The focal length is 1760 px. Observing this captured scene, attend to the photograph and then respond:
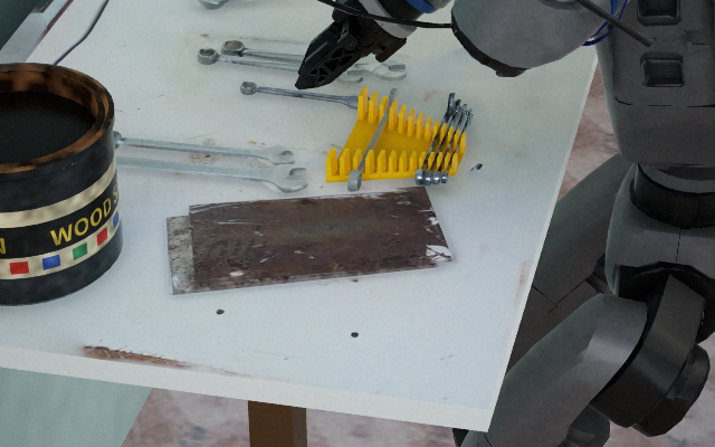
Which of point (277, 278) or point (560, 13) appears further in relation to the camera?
point (277, 278)

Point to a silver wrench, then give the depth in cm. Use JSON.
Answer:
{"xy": [253, 87], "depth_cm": 153.5}

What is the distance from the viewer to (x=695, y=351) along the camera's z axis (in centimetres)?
144.1

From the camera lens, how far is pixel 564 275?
165.6 cm

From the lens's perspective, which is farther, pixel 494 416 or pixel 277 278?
pixel 494 416

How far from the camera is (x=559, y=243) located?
164.3cm

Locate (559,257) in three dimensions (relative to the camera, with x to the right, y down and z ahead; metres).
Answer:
(0.189, 0.032, 1.648)

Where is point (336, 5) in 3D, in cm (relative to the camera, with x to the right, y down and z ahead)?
(-1.6, -17.2, 138.1)

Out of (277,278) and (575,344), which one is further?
(575,344)

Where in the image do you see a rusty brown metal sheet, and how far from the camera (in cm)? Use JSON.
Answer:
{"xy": [413, 226], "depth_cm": 136.2}

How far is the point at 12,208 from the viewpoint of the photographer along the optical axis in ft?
4.06

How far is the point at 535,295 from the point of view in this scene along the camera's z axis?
1.68 meters

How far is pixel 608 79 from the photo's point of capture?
1.36 meters

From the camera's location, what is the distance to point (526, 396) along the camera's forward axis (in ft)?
4.78

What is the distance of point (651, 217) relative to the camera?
1.47m

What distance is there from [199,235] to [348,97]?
9.30 inches

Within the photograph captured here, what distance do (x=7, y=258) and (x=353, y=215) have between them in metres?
0.28

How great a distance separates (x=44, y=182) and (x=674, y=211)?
20.78 inches

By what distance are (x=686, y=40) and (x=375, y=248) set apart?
280 mm
